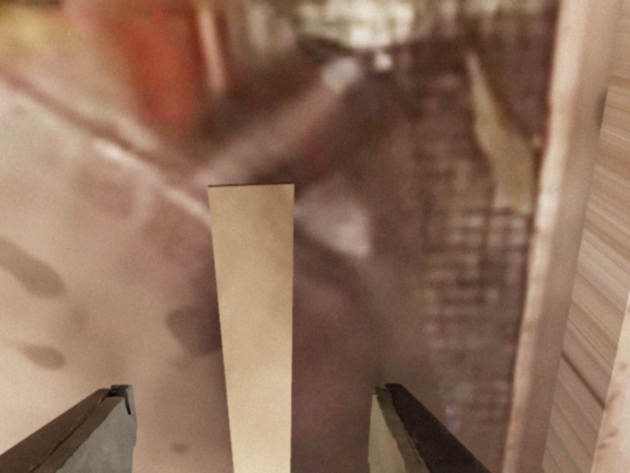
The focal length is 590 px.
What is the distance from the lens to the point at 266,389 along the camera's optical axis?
94 mm

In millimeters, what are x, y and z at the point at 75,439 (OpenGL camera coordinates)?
(-30, -25, -72)

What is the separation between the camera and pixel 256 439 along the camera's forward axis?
0.098m

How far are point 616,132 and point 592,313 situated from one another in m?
0.026

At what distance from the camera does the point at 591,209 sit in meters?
0.086

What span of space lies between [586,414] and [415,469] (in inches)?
1.58

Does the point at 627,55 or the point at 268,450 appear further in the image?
the point at 268,450

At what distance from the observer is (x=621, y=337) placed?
0.262 feet

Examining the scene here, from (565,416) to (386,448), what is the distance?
0.037 meters

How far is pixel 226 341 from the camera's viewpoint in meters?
0.091

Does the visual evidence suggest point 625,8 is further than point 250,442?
No

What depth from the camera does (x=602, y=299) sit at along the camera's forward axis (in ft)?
0.275

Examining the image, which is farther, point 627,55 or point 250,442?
point 250,442

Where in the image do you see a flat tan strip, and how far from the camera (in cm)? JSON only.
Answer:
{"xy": [245, 235], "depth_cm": 8.4}

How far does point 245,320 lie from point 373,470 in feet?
0.097

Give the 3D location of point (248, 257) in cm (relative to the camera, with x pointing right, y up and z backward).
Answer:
(-1.0, -0.3, -8.5)

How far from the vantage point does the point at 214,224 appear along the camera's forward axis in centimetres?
8.3

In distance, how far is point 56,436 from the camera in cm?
7.3
